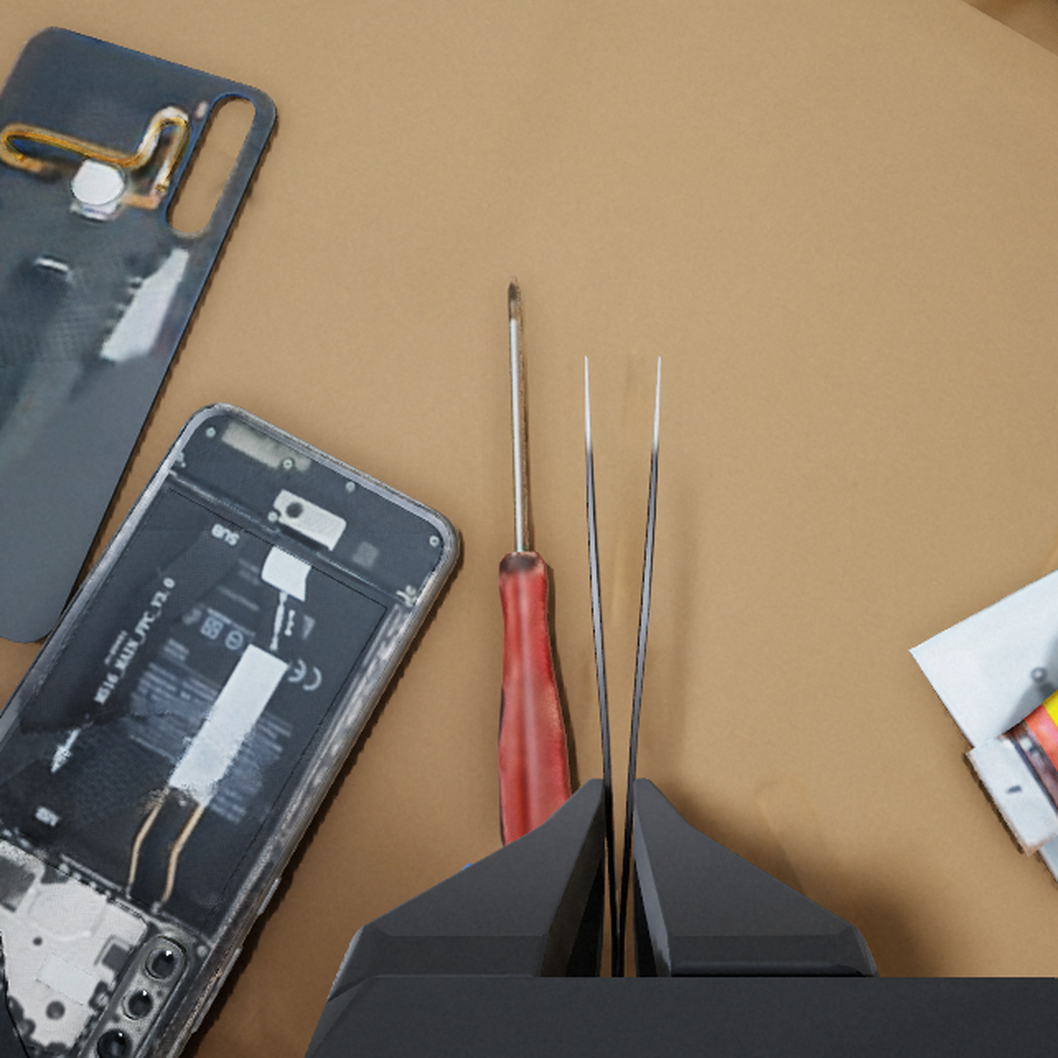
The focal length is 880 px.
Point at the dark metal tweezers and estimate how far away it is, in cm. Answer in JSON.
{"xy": [620, 943], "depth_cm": 15.2}
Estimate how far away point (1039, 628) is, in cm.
21.5
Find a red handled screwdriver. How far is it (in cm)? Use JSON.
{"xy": [534, 791], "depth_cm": 19.5}
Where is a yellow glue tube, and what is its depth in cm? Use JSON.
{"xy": [1040, 767], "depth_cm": 20.5}
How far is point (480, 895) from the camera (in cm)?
9.5
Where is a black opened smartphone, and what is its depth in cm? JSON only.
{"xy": [116, 905], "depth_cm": 19.8}
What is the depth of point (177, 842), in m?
0.200
